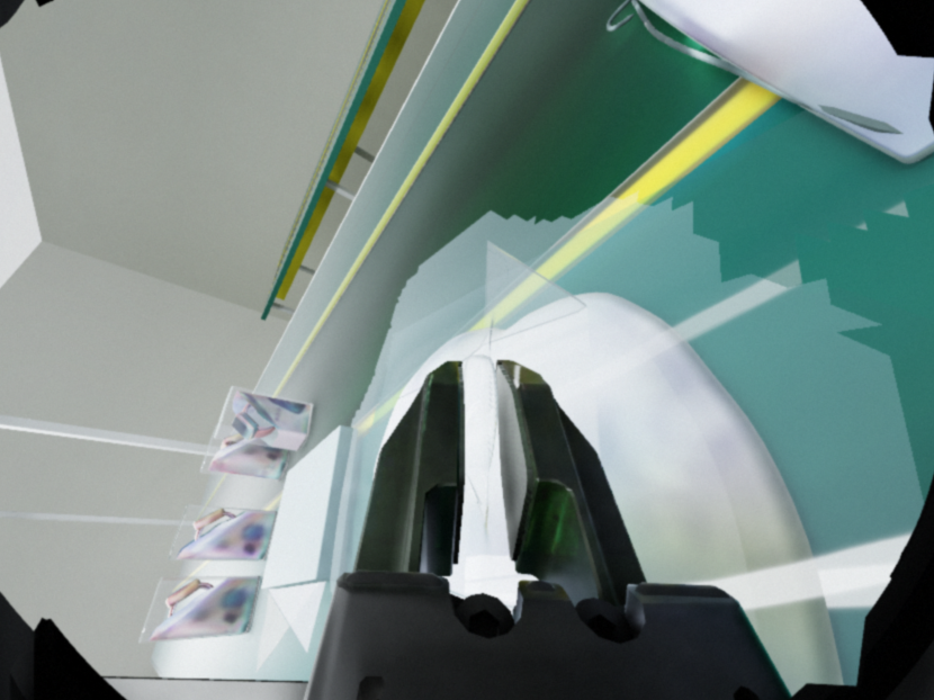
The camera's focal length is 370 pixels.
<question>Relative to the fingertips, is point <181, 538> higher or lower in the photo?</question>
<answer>lower</answer>
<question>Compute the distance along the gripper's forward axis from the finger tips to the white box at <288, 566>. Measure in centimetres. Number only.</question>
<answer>10.8</answer>
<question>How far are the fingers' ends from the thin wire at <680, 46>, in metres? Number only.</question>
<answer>0.209</answer>
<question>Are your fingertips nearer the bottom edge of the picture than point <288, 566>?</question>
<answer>no</answer>
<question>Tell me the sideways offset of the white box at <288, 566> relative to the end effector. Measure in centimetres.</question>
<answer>left 18.7</answer>
